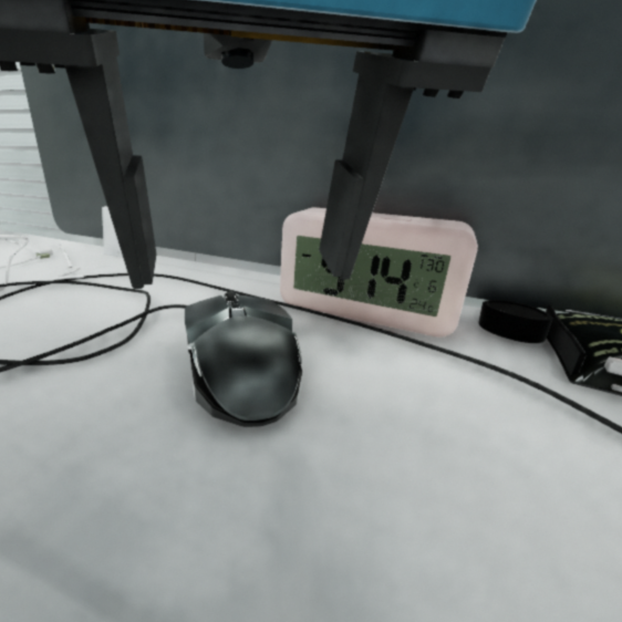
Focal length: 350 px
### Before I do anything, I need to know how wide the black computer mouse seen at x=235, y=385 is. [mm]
For the black computer mouse seen at x=235, y=385, the width is 58mm.

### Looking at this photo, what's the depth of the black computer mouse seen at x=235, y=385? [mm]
The black computer mouse seen at x=235, y=385 appears at a camera distance of 162mm.

